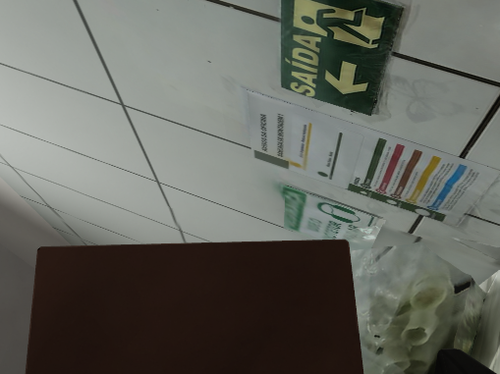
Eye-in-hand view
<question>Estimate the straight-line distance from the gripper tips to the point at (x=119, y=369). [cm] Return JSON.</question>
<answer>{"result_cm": 2}</answer>
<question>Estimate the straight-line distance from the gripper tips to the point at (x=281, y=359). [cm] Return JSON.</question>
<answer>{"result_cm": 2}</answer>
